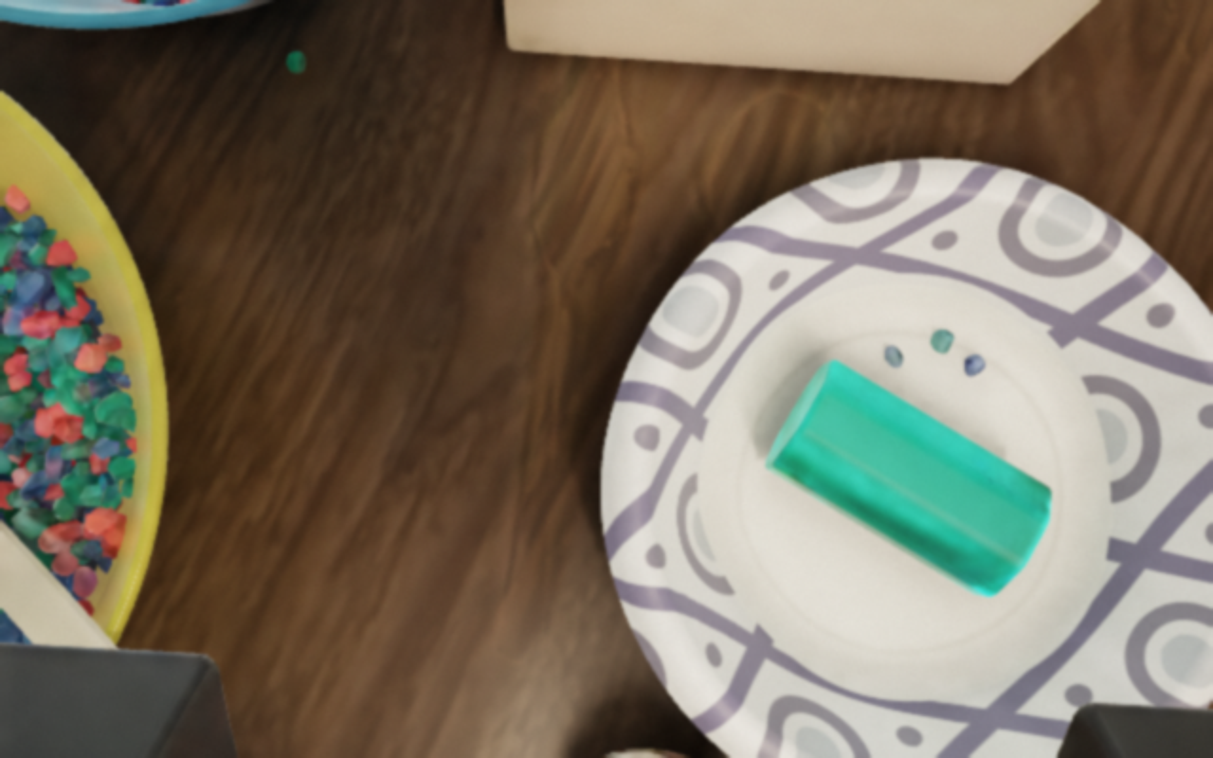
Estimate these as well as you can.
Query: The green cylinder block — how long is it?
Result: close to 63 millimetres
Query: What would you say the width of the green cylinder block is?
Result: About 30 millimetres across.
Query: What's the z-distance of the green cylinder block from the camera?
Result: About 275 millimetres from the camera.
